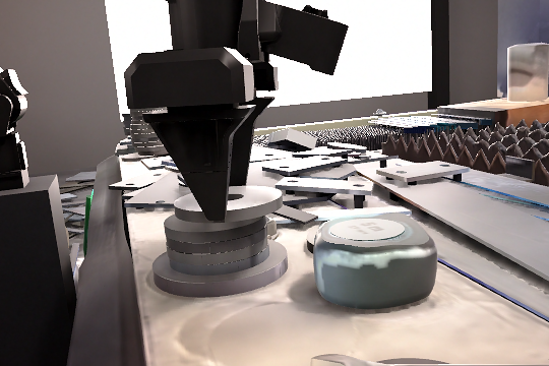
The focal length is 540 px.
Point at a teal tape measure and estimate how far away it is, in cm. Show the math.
Pixel: (357, 247)
Edge pixels: (314, 267), (436, 256)
Size in pixels = √((436 - 314)² + (267 - 256)²) = 122 px
Real size ≈ 7.3 cm
Distance = focal length × real size / size in pixels = 540 × 7.3 / 122 = 32.3 cm
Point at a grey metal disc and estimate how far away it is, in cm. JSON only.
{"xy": [205, 257], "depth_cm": 36.3}
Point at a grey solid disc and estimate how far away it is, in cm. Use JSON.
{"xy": [267, 268], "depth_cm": 37.0}
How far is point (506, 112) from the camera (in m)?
1.272
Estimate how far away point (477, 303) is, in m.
0.318
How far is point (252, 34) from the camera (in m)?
0.321
